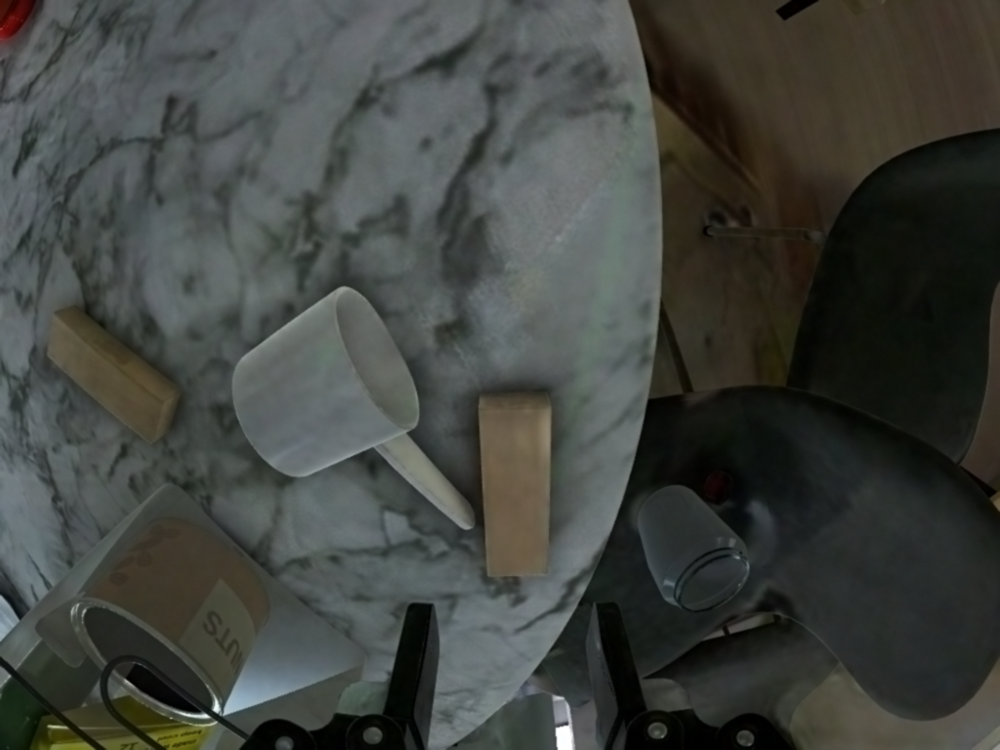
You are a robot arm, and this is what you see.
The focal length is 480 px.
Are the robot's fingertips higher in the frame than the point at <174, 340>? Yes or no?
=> no
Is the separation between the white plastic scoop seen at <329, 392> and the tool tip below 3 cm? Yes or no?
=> no
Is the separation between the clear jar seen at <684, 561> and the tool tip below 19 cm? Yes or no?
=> no
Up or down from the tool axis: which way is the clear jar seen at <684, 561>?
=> down
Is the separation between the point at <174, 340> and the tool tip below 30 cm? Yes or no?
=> yes
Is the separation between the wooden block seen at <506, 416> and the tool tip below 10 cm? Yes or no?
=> yes
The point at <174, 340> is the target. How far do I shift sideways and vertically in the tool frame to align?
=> 13.8 cm left; 6.5 cm up
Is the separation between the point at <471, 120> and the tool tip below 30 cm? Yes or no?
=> yes
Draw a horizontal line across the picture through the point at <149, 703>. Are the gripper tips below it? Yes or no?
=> no
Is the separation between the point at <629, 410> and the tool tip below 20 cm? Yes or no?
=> yes
